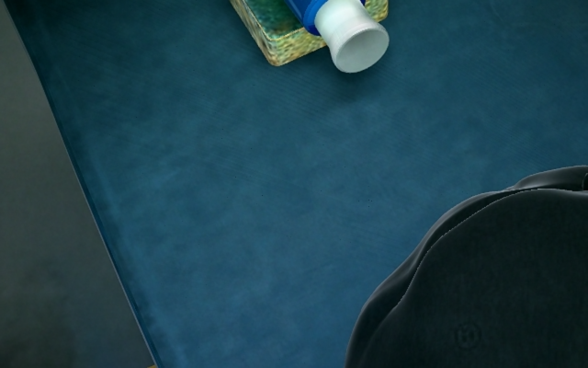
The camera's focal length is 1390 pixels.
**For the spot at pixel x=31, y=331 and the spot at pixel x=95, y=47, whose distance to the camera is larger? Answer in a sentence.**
Of the spot at pixel x=31, y=331 and the spot at pixel x=95, y=47, the more remote from the camera is the spot at pixel x=31, y=331.

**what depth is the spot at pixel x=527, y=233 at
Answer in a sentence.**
The spot at pixel x=527, y=233 lies at roughly 19.2 inches from the camera.

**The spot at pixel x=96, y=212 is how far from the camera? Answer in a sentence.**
The depth at the spot at pixel x=96, y=212 is 26.8 inches.

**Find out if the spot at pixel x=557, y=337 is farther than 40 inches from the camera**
no

